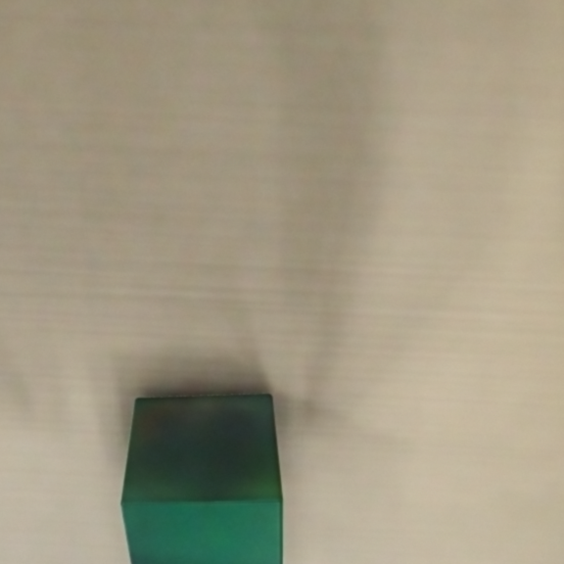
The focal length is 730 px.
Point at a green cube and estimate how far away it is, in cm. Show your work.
Location: (223, 493)
Edge pixels: (120, 499), (282, 495)
Apparent size = sqrt((282 - 120)^2 + (499 - 495)^2) = 162 px
Physical size: about 2.0 cm
Depth = focal length * physical size / apparent size = 730 * 2.0 / 162 = 9.0 cm
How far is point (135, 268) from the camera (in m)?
0.097
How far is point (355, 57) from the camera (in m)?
0.081
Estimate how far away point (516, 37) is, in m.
0.079
